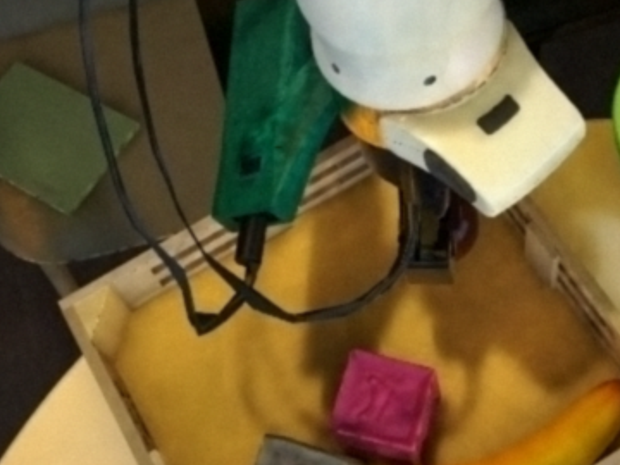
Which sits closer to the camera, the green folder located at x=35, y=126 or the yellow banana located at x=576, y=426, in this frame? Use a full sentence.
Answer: Comparing the green folder located at x=35, y=126 with the yellow banana located at x=576, y=426, the nearer to the camera is the yellow banana.
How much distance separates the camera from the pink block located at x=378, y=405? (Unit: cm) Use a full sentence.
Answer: The camera's distance to the pink block located at x=378, y=405 comes out to 64.7 centimeters.
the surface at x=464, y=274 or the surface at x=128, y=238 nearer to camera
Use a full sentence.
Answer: The nearer to the camera, of the surface at x=464, y=274 and the surface at x=128, y=238, is the surface at x=464, y=274.
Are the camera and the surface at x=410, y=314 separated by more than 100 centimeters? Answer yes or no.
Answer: no
